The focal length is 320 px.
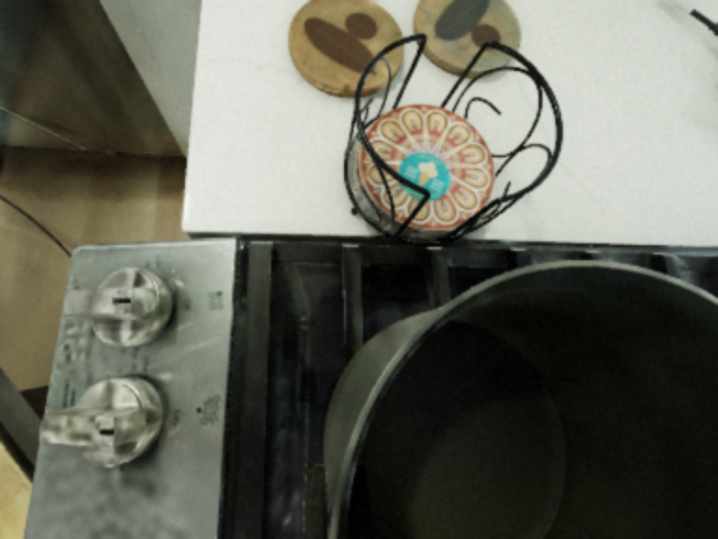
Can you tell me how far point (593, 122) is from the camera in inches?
12.80

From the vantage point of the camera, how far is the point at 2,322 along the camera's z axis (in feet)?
2.940

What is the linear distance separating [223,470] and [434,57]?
35.9cm

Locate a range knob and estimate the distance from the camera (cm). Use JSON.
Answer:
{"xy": [135, 425], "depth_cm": 17.1}

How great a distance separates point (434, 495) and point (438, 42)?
1.128 feet

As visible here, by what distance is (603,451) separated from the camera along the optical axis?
0.193m

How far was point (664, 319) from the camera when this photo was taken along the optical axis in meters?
0.133

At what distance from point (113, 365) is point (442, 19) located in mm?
389

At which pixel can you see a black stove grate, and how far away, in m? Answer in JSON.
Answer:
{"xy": [432, 261], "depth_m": 0.229}

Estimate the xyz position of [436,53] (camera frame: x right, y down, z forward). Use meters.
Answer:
(0.063, -0.187, 0.293)

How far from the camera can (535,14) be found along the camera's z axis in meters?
0.341

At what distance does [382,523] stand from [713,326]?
17.2cm

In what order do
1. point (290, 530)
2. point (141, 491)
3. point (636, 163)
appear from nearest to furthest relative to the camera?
point (141, 491), point (290, 530), point (636, 163)

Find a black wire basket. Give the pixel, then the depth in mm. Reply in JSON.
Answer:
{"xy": [543, 176], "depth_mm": 195}

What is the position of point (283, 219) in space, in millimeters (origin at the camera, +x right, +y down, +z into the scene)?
(-60, -37, 240)

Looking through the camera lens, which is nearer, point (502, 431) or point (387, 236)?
point (502, 431)

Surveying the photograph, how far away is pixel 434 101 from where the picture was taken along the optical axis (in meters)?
0.293

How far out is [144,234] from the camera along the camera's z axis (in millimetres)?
1053

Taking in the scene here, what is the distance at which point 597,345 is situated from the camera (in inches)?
6.66

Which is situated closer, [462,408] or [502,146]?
[462,408]
